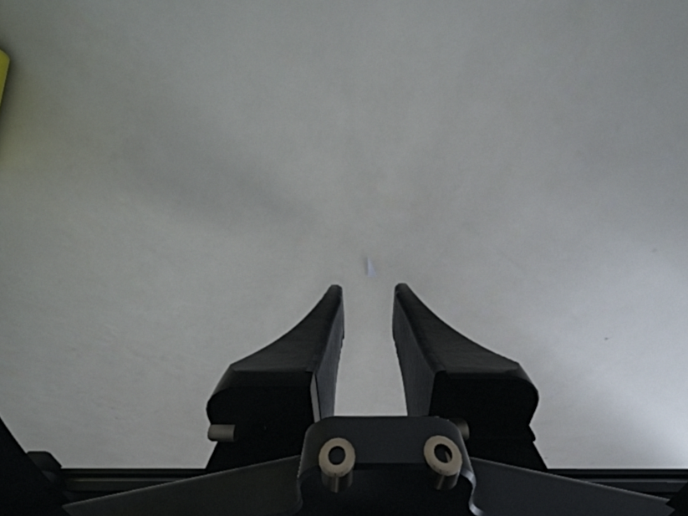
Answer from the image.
the spot at pixel <653, 152> observed depth - 13 centimetres
the spot at pixel <42, 221> observed depth - 16 centimetres
the spot at pixel <364, 333> observed depth - 18 centimetres
the spot at pixel <55, 503> observed depth - 1 centimetre
